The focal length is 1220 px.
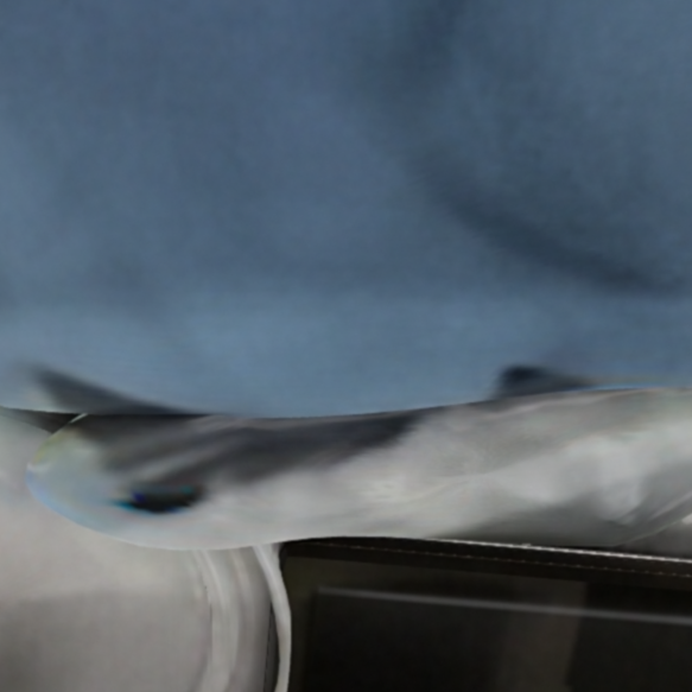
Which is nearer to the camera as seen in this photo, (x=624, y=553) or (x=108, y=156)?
(x=108, y=156)

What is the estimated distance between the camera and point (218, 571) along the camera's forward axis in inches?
5.80

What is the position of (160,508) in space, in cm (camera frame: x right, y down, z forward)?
(-2.0, 1.7, 13.0)

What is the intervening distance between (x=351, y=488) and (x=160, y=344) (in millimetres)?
26

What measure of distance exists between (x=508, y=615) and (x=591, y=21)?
0.234 ft

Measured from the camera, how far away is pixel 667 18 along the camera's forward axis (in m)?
0.105

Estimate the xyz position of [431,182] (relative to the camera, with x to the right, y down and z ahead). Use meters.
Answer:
(0.008, -0.015, 0.111)

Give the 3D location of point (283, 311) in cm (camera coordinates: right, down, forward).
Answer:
(-0.6, -0.3, 12.0)

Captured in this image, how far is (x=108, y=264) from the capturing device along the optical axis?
0.117m

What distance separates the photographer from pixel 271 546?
14.3cm

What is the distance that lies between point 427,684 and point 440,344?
0.167 feet

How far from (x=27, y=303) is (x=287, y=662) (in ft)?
0.188

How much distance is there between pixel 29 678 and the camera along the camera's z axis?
0.159 metres

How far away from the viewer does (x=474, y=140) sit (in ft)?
0.355

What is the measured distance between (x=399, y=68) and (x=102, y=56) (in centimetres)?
2.6

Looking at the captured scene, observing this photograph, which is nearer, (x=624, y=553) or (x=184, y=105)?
(x=184, y=105)

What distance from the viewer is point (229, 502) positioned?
130mm

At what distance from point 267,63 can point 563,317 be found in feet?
0.123

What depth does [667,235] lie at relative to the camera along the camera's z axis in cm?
11.3

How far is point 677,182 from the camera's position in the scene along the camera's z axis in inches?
4.40
